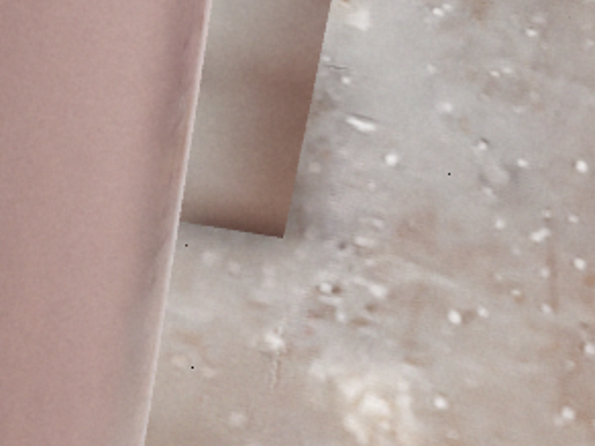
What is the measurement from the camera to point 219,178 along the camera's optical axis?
1.871 ft

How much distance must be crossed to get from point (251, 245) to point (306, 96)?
5.7cm

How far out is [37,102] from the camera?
344mm

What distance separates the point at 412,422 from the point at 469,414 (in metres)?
0.01

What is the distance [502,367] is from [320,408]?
1.78 inches

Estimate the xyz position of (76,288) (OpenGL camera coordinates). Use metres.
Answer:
(-0.034, -0.010, -0.381)

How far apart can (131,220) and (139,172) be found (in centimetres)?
1.1

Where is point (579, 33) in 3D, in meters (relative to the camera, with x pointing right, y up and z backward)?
(0.074, 0.050, -0.651)

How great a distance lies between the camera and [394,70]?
0.63 metres

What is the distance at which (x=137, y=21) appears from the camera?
1.132 ft

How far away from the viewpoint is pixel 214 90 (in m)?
0.54

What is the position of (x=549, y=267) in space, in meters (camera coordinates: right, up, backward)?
(0.060, -0.011, -0.594)

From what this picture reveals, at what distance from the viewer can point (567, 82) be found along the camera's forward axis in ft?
2.09

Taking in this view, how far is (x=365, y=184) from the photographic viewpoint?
1.983 ft

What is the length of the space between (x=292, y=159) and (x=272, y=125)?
0.01 meters

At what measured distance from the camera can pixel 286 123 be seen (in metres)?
0.55

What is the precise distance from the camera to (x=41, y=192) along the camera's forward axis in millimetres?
359

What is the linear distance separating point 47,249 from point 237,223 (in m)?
0.22
